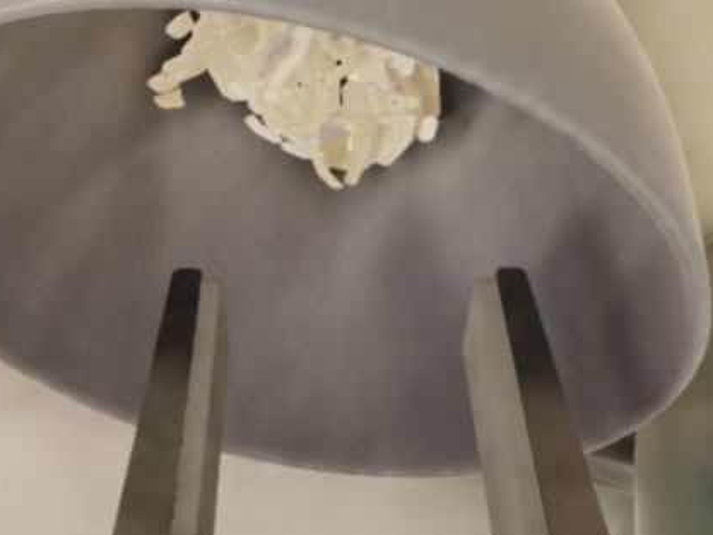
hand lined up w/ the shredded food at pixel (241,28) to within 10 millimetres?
nope
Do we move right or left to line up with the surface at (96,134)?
left
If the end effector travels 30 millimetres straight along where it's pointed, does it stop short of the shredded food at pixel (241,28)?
yep
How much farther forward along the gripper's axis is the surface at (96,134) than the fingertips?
74 millimetres
